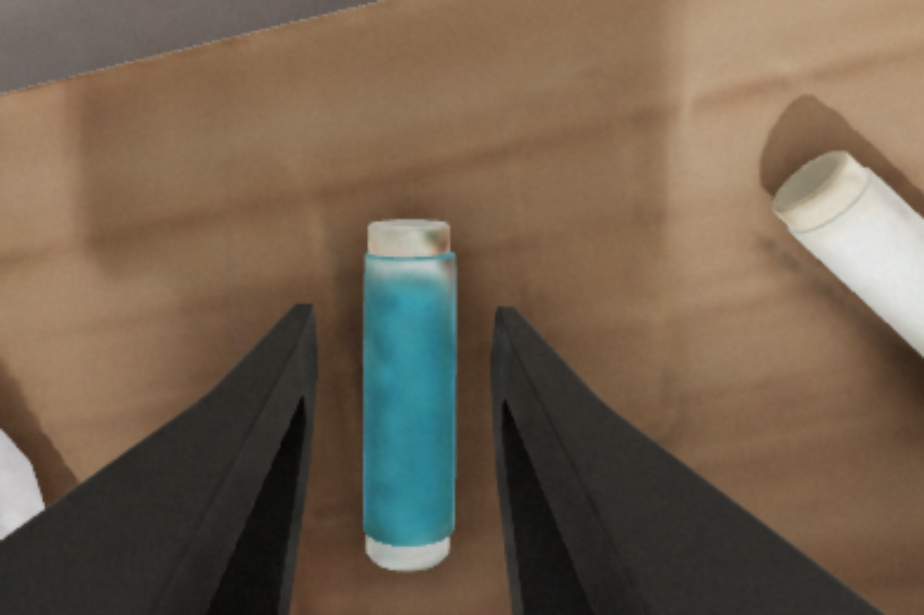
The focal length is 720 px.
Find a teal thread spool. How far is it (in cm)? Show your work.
Location: (416, 349)
Opposite edges: (408, 219), (408, 570)
Size in pixels = 570 - 219 = 351 px
Real size: about 6.0 cm
Distance = focal length * real size / size in pixels = 720 * 6.0 / 351 = 12.3 cm
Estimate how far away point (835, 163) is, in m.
0.121
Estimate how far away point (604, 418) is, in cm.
7.7
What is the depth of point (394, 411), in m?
0.120
